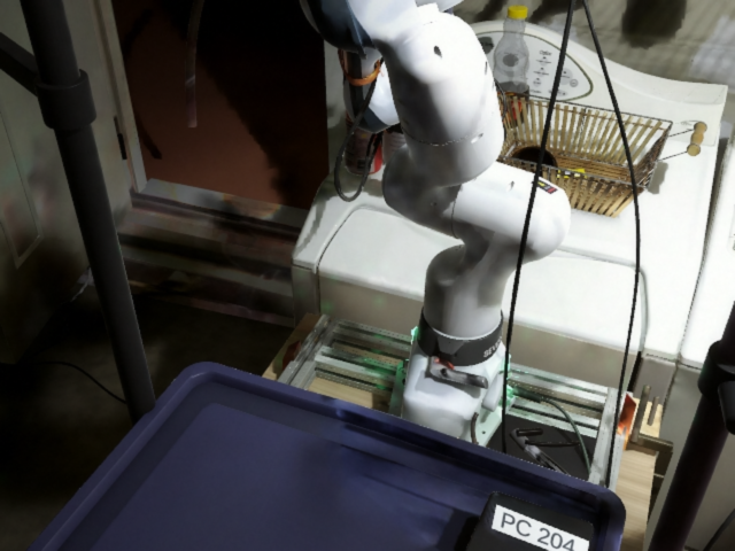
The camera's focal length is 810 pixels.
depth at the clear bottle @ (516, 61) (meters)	1.60
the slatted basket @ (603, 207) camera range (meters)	1.42
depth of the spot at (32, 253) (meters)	2.22
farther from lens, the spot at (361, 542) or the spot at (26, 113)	spot at (26, 113)
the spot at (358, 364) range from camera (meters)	1.30
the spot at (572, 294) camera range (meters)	1.35
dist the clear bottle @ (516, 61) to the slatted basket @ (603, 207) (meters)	0.37
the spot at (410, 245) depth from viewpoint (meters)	1.44
